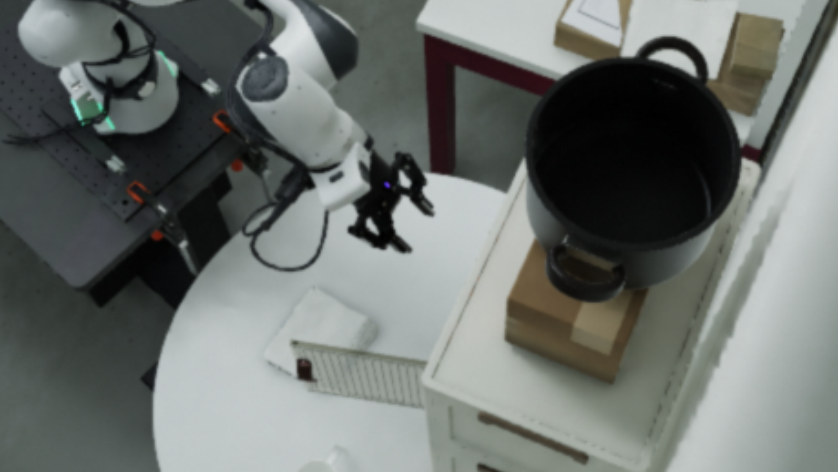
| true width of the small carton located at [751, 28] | 0.1 m |
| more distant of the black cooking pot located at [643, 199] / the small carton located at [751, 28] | The small carton |
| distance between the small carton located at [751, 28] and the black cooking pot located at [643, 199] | 1.2 m |
